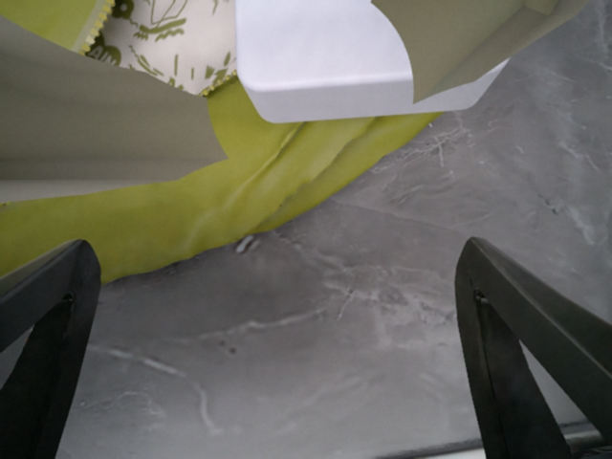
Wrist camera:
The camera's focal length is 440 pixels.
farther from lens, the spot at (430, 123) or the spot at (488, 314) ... spot at (430, 123)
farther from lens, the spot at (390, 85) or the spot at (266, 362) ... spot at (266, 362)
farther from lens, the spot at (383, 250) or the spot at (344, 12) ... spot at (383, 250)
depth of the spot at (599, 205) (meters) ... 0.253
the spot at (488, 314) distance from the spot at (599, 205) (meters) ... 0.202
